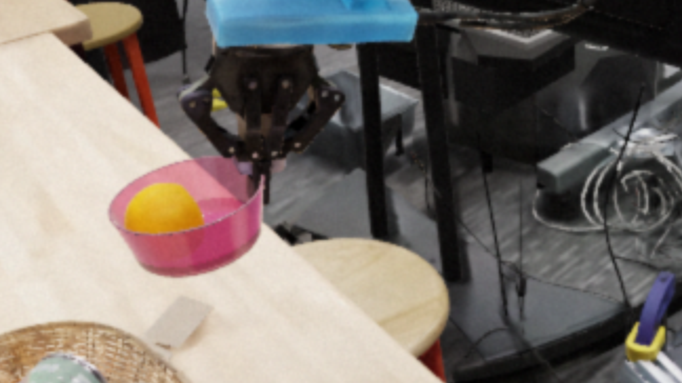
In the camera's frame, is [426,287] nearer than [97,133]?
No

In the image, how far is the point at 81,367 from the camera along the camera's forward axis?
0.752 meters

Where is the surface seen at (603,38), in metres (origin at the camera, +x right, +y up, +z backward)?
(0.457, 0.266, -1.780)

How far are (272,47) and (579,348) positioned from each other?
1.478m

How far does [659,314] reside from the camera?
3.017 ft

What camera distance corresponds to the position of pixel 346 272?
59.73 inches

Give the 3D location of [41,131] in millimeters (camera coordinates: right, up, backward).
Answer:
(-373, 76, -1307)

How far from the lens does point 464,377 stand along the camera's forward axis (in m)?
2.012

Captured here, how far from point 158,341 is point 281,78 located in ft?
0.868

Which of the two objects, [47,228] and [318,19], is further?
[47,228]

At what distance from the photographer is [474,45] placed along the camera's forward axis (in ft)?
6.787

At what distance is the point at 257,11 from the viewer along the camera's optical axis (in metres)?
0.648

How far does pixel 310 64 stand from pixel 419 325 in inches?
26.88

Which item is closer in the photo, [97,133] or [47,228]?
[47,228]

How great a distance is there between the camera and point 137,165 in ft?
3.905

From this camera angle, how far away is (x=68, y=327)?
822mm

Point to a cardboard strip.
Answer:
(184, 316)

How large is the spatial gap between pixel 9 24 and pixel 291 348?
1.054m
